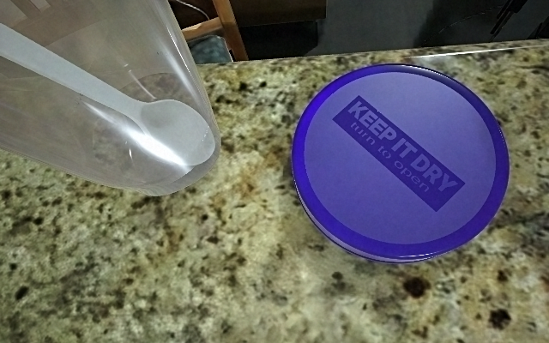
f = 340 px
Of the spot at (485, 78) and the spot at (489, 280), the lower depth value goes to the spot at (489, 280).
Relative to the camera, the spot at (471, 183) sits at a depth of 170mm.
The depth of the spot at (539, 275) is 174mm.
